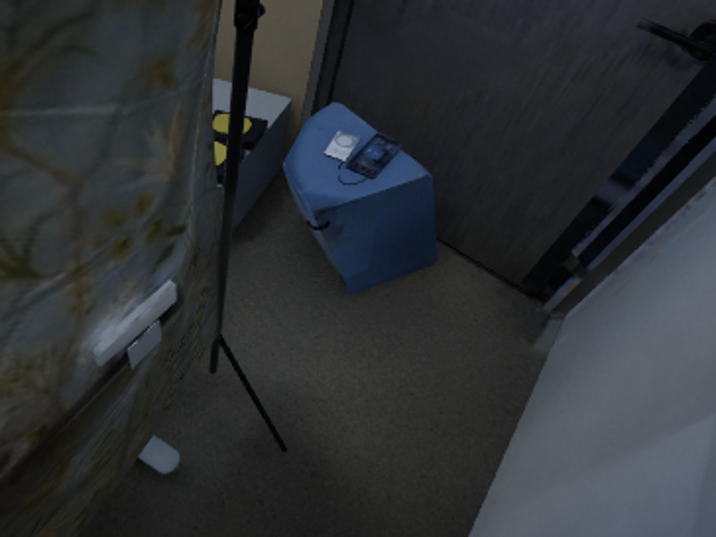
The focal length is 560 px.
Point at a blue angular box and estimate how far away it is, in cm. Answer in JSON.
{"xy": [372, 217], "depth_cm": 164.1}
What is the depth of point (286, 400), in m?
1.668
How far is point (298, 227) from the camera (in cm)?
203.0
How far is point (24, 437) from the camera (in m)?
0.628
